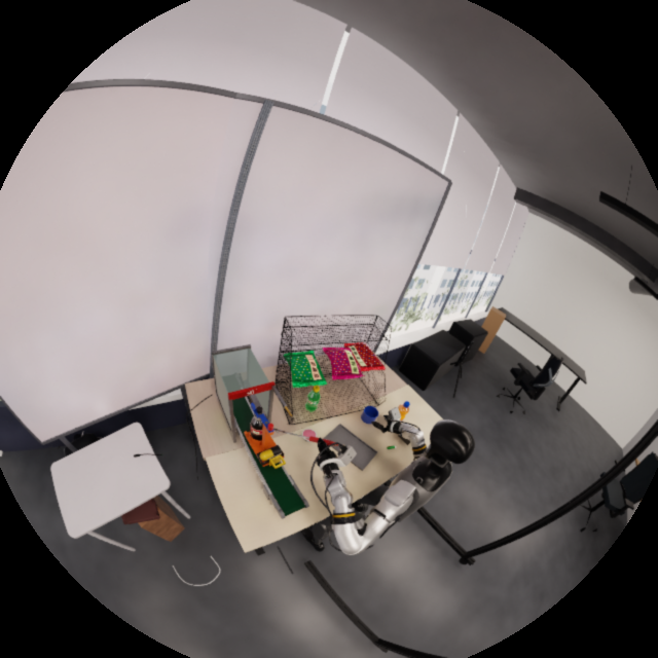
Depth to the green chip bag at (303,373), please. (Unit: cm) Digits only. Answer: 102.1
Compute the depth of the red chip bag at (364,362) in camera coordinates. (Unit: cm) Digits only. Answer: 117.2
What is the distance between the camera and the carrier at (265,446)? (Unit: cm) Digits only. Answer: 81.0
